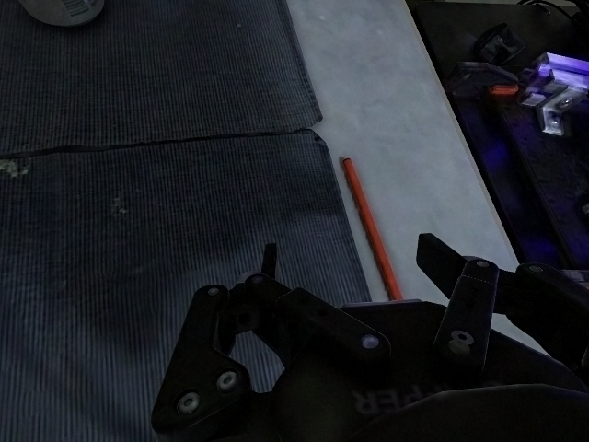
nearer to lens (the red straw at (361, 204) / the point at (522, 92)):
the red straw at (361, 204)
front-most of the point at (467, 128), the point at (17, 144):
the point at (17, 144)
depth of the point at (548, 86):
29.9 centimeters
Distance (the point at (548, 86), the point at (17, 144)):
52.4 centimeters
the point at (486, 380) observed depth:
6.8 centimeters
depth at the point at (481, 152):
31.3 centimeters
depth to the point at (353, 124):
26.8 centimeters
